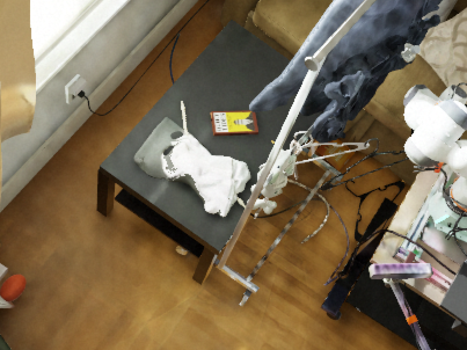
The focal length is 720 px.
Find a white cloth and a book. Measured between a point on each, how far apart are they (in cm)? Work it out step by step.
White cloth: pixel (213, 181), depth ≈ 270.5 cm
Book: pixel (238, 122), depth ≈ 288.3 cm
Offset in the image plane ≈ 25.3 cm
Depth offset = 288.3 − 270.5 = 17.8 cm
Straight-line distance = √(offset in the image plane² + depth offset²) = √(25.3² + 17.8²) = 30.9 cm
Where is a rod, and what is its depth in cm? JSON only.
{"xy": [359, 144], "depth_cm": 261.0}
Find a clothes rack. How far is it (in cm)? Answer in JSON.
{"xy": [322, 52], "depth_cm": 166.5}
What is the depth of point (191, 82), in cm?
292.1
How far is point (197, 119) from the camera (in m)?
2.862
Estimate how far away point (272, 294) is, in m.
3.140
